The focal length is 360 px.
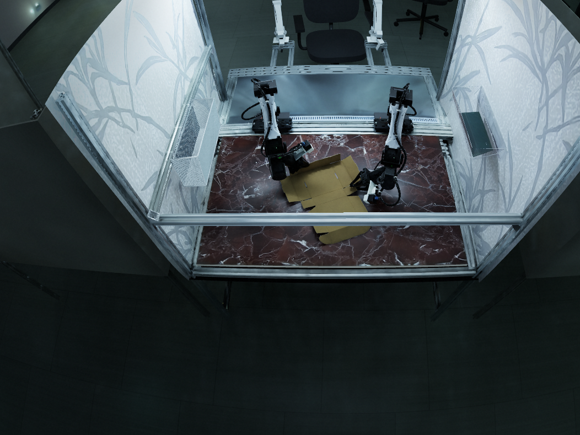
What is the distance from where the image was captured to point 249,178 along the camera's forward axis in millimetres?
1635

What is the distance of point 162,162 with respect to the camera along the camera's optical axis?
4.056 feet

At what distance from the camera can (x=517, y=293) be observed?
1.97 metres

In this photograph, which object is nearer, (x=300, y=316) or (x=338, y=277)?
(x=338, y=277)

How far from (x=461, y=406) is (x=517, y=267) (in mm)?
994

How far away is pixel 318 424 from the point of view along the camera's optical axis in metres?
1.71

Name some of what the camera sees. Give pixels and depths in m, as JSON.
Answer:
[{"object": "white wire basket", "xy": [210, 133], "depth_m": 1.402}, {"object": "clear plastic bin", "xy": [471, 101], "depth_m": 1.378}]

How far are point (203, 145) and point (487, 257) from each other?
1162 millimetres

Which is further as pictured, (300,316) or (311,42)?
(311,42)

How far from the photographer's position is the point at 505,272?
6.730ft

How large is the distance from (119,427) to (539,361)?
256.9cm

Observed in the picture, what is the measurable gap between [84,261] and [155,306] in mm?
796

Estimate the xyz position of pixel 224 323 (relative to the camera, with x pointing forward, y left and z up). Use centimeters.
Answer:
(205.6, 39.1, -62.6)

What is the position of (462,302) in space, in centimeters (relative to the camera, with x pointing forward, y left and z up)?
(198.8, -105.2, -51.6)

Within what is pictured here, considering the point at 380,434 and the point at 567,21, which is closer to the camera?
the point at 567,21

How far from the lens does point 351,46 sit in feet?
8.64

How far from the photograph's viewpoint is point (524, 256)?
1.36 m

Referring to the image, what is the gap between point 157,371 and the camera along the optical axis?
6.291 ft
